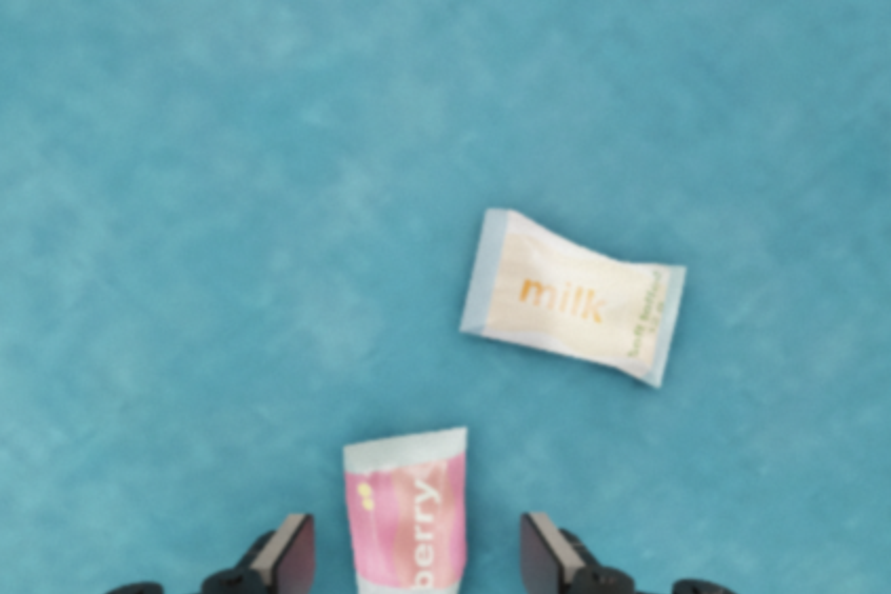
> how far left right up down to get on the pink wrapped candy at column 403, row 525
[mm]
Left by 5 millimeters / up by 2 millimeters
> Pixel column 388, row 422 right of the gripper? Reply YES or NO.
NO
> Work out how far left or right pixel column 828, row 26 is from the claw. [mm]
Right by 142 millimeters
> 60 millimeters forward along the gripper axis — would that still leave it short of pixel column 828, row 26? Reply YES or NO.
NO
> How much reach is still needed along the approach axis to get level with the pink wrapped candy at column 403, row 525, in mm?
10 millimeters
